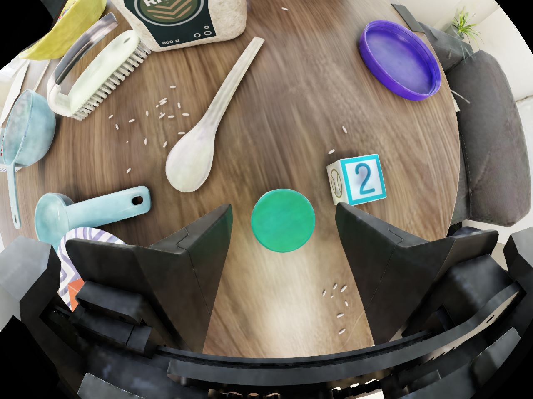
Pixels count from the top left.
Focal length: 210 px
Query: 0.024m forward along the gripper axis — would that still leave it short of the light blue measuring cup at 38,144?
Result: Yes.
Query: The brush at 93,75 - right of the hand or not?
Result: No.
Query: Say how far the tool tip is from the toy alphabet block at 366,174.
Result: 0.059m.
Query: fingertips to the wooden spoon at 185,168, forward component along the approach axis only?
Result: 0.049m.
Query: how far ahead along the gripper direction is the purple lid at 385,60
Result: 0.098m.
Query: Tell the distance of the fingers tips to the small teal measuring cup at 53,205.
Result: 0.233m.
Query: by how far is the brush at 93,75 above or below the gripper axis in the wrist cam image
Result: Up by 0.106m.
Query: How far is it, along the gripper's heading, from the fingertips to the brush at 93,75?
Result: 0.067m.
